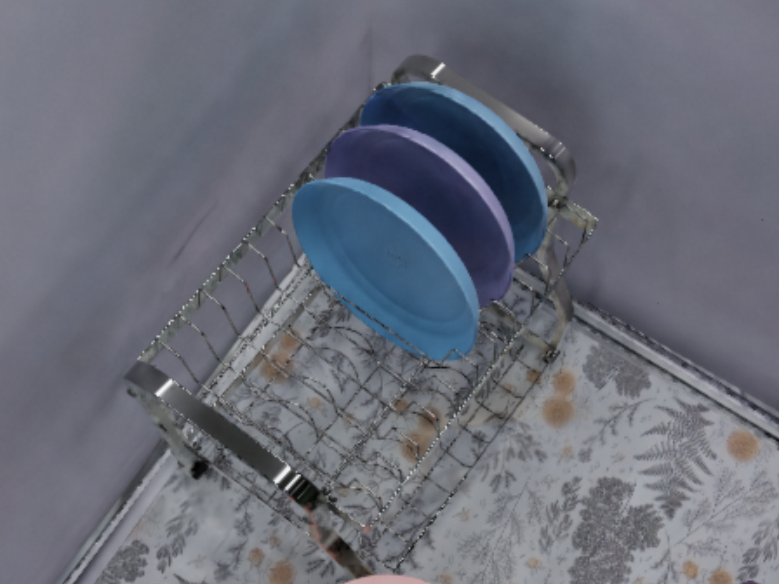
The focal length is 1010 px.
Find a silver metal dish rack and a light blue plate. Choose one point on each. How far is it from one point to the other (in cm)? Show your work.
Silver metal dish rack: at (179, 400), depth ≈ 81.4 cm
Light blue plate: at (371, 245), depth ≈ 89.1 cm
Offset across the image ≈ 20.1 cm
Depth offset = 89.1 − 81.4 = 7.7 cm
Distance = √(offset across the image² + depth offset²) = √(20.1² + 7.7²) = 21.5 cm
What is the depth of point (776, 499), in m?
1.270
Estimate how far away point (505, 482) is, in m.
1.249
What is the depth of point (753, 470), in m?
1.279
